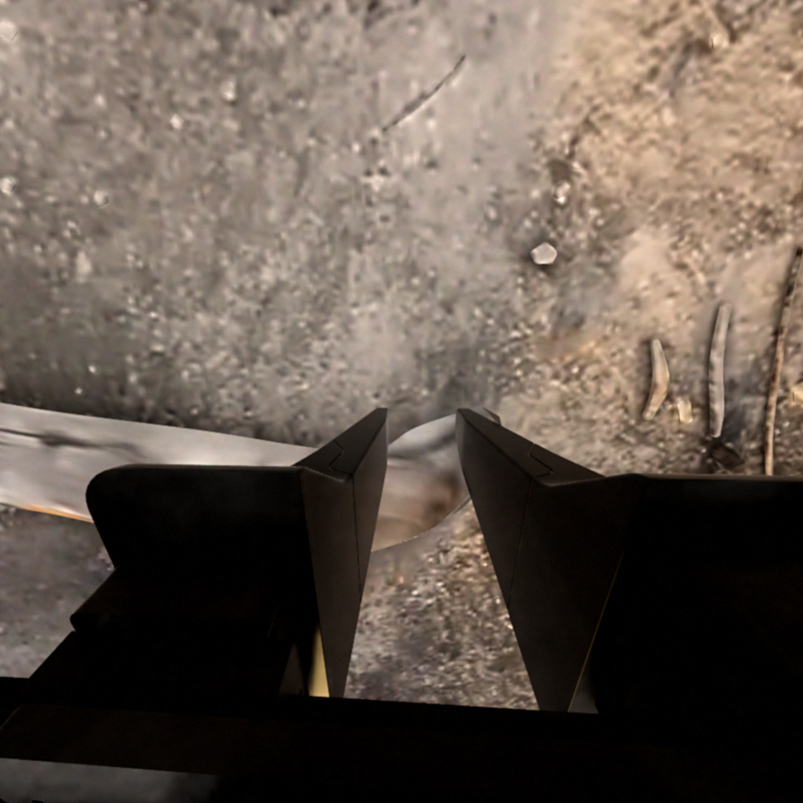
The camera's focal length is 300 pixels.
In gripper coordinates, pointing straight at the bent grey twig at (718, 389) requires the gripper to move down.
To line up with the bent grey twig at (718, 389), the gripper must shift right.
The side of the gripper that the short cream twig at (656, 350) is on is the right.
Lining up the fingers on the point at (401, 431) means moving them 0.7 centimeters to the left and 4.0 centimeters down.
